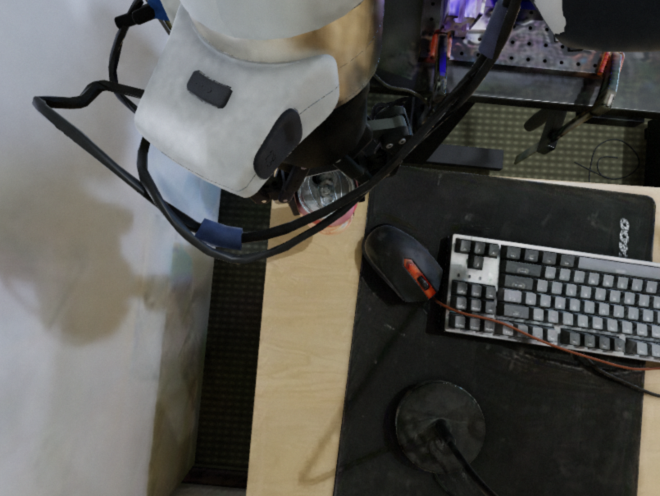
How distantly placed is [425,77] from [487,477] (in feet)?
1.907

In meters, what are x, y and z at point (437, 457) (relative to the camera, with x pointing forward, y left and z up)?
(0.446, -0.139, -0.271)

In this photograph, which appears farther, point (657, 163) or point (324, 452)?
point (657, 163)

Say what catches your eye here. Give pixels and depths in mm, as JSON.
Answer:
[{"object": "black mouse", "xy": [408, 273], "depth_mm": 446}, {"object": "black lamp", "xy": [430, 411], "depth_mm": 451}]

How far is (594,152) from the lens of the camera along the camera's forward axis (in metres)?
1.285

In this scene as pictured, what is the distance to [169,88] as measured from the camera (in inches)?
5.92

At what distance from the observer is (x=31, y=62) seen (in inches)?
18.17

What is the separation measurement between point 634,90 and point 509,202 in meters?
0.278

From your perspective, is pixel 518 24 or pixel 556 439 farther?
pixel 518 24

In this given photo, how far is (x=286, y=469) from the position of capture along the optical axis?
1.536 ft

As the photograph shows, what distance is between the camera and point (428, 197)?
19.60 inches

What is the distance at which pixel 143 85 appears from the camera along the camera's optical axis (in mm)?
729

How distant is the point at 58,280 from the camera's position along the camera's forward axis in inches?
20.96

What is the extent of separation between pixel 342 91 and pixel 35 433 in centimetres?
66.5

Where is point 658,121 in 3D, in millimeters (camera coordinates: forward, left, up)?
(1228, -1141, 438)

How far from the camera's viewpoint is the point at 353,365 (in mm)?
477

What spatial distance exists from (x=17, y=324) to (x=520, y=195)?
723 millimetres

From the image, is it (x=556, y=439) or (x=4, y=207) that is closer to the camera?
(x=4, y=207)
